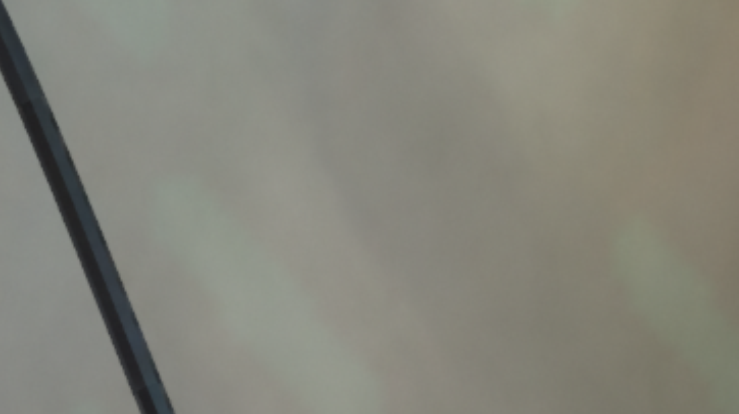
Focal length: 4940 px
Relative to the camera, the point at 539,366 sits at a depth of 1.010 m.
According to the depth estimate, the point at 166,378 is 0.927 m from the camera.
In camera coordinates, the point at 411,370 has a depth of 0.980 m.
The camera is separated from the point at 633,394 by 1.033 m.
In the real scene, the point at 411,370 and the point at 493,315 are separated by 0.028 m, point to point.
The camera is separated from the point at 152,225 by 0.925 m.
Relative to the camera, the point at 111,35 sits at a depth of 0.918 m.
